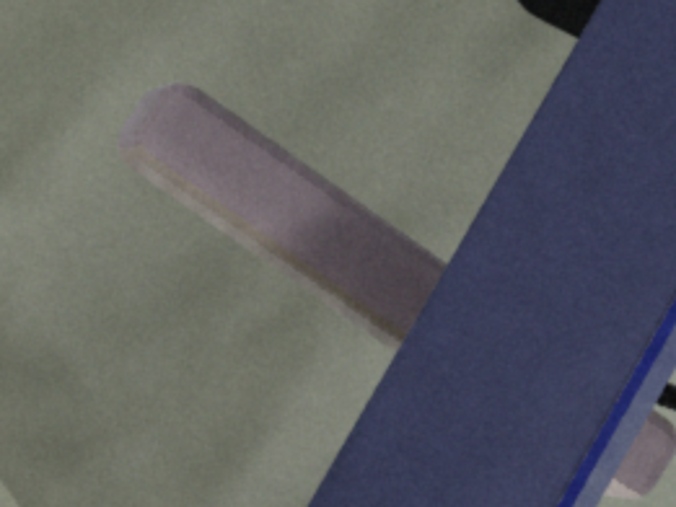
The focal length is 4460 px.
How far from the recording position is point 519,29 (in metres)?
0.97

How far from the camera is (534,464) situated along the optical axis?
0.51 meters

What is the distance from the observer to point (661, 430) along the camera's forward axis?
24.66 inches

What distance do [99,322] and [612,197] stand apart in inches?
17.66

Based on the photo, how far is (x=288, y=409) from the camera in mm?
953

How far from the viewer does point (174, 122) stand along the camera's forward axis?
23.95 inches

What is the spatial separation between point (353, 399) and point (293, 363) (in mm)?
15

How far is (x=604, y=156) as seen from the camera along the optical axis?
52.1 cm

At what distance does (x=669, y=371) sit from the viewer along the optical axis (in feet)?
1.78

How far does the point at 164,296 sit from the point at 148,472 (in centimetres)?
3.9

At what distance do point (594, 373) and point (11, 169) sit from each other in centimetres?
46.7

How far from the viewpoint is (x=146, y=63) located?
0.97 m

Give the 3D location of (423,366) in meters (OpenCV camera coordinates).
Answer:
(0.010, 0.013, 0.515)

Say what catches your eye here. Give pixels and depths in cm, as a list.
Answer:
- slim elongated bar (299,226): 61.3 cm

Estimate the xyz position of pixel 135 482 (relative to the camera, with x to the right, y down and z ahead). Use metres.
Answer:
(-0.043, 0.049, 0.951)
